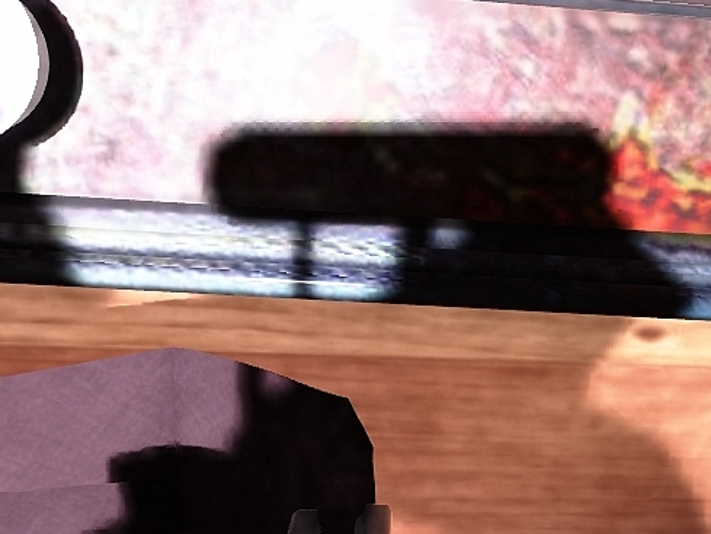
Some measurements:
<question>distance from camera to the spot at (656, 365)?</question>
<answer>334 mm</answer>
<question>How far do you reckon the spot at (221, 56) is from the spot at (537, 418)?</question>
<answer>204 mm</answer>
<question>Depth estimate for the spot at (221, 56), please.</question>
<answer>267 mm</answer>
